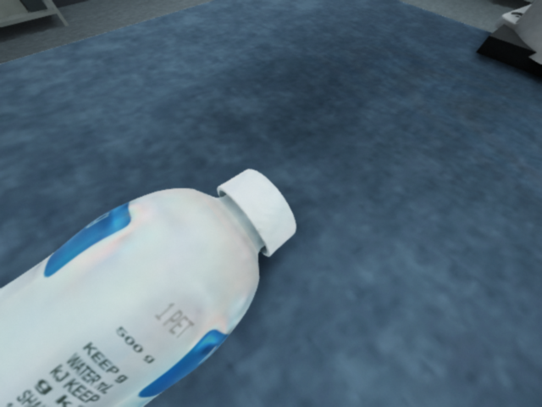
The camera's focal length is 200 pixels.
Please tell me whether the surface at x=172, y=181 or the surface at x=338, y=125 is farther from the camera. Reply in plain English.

The farther one is the surface at x=338, y=125.

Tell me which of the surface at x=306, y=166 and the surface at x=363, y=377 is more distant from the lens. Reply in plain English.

The more distant is the surface at x=306, y=166.

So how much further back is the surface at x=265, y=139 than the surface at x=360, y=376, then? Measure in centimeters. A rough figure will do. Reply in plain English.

Looks like 7 centimetres.

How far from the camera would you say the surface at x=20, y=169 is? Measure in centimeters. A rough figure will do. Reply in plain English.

Roughly 15 centimetres from the viewpoint.

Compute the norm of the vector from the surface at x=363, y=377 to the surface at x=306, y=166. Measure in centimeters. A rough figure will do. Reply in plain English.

Straight line: 13 centimetres.

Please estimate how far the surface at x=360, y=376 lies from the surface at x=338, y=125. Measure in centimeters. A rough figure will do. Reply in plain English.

About 17 centimetres, straight-line.

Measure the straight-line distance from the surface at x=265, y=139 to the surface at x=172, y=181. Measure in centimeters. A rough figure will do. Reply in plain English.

roughly 8 centimetres

